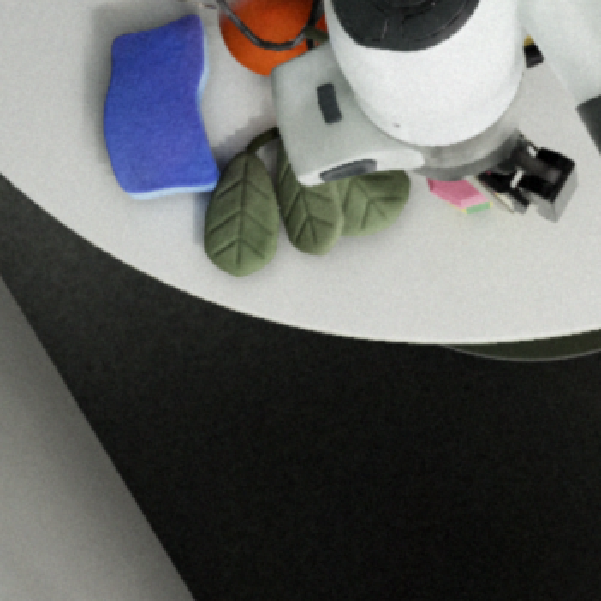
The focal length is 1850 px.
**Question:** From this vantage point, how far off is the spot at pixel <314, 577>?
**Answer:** about 2.2 metres

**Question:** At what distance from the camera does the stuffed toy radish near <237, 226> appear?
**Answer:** about 1.2 metres

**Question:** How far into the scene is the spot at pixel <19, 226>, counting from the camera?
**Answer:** about 2.4 metres

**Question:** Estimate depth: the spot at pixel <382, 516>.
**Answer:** about 2.2 metres

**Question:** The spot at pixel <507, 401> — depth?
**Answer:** about 2.2 metres

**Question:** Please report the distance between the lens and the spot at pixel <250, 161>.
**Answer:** about 1.2 metres

